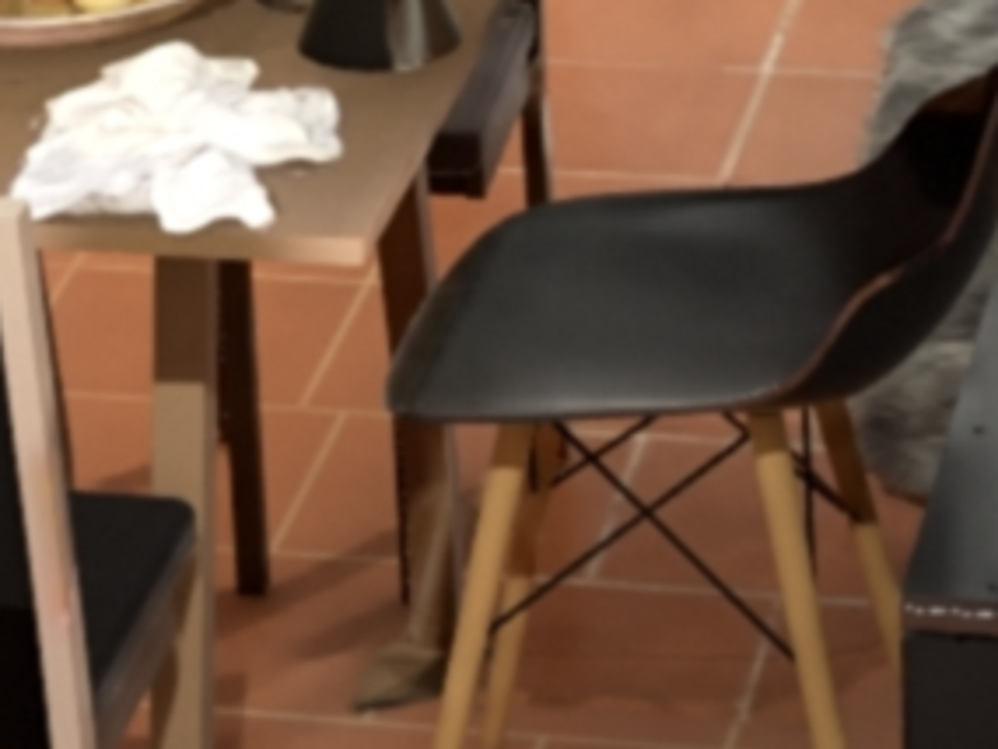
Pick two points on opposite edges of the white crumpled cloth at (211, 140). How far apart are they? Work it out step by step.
Actual size: about 20.7 cm
Edge pixels: (46, 125), (339, 153)
Apparent size = sqrt((339 - 46)^2 + (153 - 125)^2) = 294 px
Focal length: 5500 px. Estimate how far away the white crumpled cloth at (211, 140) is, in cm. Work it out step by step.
Depth = focal length * actual size / apparent size = 5500 * 20.7 / 294 = 387.2 cm
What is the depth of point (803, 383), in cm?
379.5
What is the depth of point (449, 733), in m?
4.009
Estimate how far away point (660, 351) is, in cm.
399.0
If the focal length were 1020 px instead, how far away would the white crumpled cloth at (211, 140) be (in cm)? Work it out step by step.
Depth = focal length * actual size / apparent size = 1020 * 20.7 / 294 = 71.8 cm
